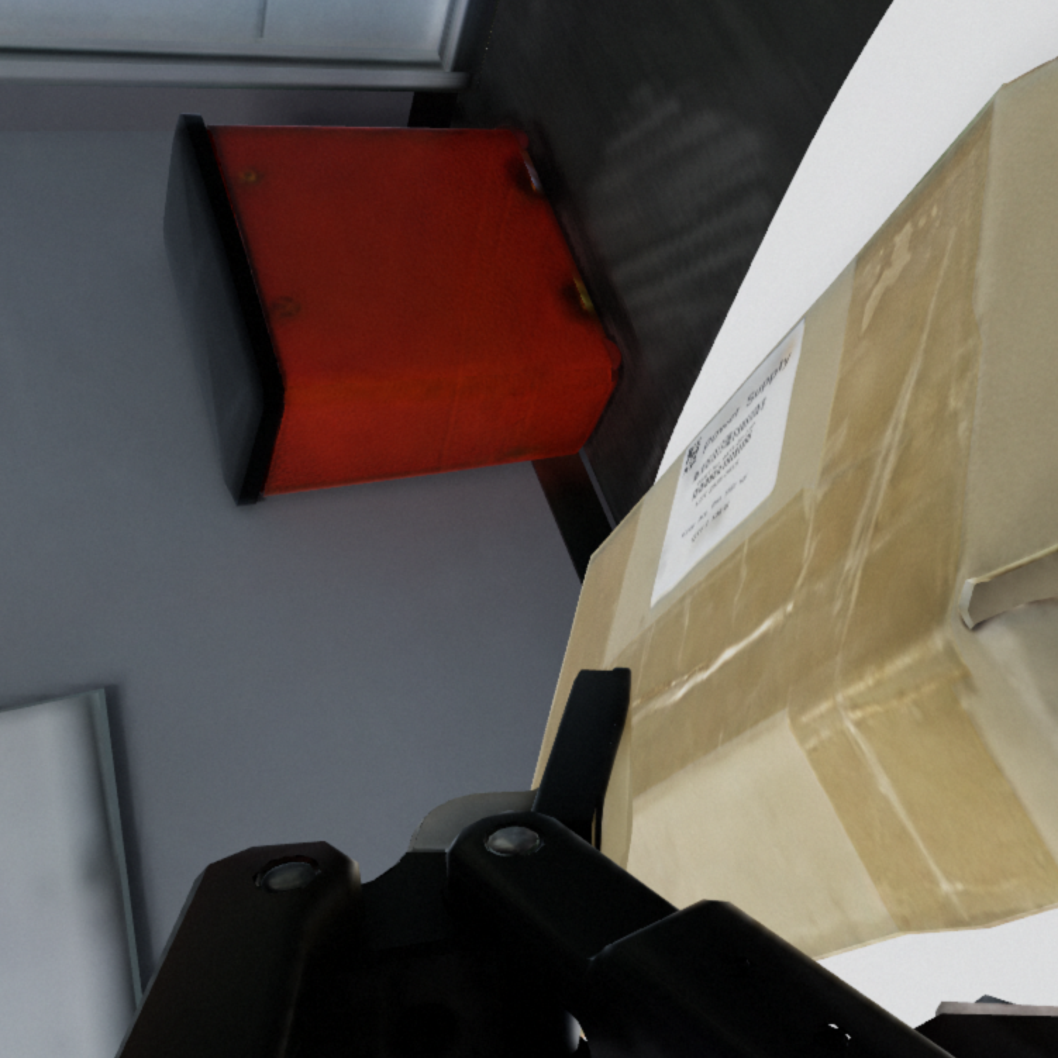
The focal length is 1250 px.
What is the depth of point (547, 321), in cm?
213.9
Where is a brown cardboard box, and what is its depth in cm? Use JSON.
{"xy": [938, 592], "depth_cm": 18.8}
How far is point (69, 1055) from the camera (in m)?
1.491
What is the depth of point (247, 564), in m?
1.989
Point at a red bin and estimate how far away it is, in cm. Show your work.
Pixel: (337, 258)
Edge pixels: (182, 314), (570, 253)
Size in the image = √((570 − 182)² + (314 − 253)²) = 393 px
True size ≈ 67.1 cm
Distance from the camera = focal length × true size / size in the image = 1250 × 67.1 / 393 = 213.4 cm
